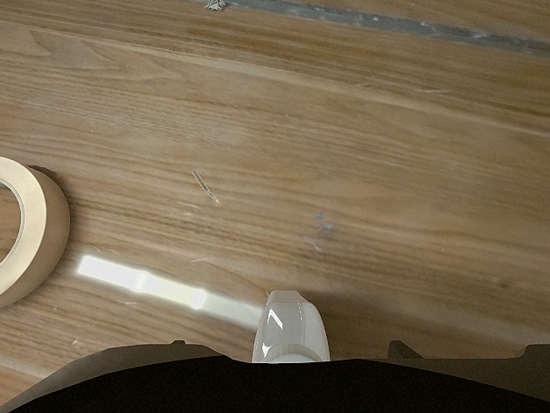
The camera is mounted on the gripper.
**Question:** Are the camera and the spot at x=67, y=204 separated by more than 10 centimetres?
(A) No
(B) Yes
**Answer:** (B) Yes

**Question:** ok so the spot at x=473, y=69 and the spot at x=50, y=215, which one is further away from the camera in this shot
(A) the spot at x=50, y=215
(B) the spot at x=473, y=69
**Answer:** (B) the spot at x=473, y=69

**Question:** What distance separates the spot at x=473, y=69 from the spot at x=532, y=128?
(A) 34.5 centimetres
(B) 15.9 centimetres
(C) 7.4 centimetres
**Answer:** (C) 7.4 centimetres

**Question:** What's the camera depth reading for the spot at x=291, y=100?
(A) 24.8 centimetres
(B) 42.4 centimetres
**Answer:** (A) 24.8 centimetres

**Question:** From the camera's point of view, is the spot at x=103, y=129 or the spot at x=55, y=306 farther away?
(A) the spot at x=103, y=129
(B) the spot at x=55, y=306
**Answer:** (A) the spot at x=103, y=129

